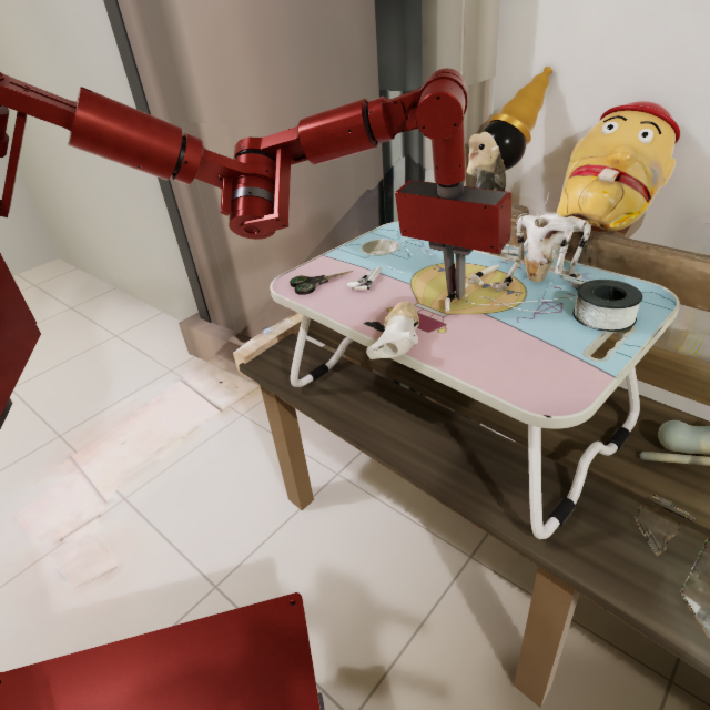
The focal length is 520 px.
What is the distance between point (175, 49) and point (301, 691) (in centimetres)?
156.1

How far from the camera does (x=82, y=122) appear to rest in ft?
1.85

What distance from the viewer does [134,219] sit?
86.86 inches

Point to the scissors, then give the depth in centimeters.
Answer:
(321,281), 93.6 centimeters

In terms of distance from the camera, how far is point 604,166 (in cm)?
89.3

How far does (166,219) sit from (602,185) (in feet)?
5.39

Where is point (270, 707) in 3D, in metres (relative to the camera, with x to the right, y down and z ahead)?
(-0.138, 0.572, 0.840)

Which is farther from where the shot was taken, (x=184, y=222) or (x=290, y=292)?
(x=184, y=222)

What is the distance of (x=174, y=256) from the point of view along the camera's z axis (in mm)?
2134

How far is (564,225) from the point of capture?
0.81 m

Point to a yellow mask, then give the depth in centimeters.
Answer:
(598, 189), 87.5 centimeters

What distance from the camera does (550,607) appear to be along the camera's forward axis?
2.773ft

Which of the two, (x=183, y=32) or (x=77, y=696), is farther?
(x=183, y=32)

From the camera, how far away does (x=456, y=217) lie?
73.0 cm

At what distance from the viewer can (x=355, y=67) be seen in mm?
1135

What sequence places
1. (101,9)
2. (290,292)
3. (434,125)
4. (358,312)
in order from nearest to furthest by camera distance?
(434,125) → (358,312) → (290,292) → (101,9)

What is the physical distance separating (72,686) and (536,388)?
92.3 centimetres

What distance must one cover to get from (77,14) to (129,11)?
1.452 ft

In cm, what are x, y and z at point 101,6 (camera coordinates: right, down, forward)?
(-79.2, -109.1, 161.6)
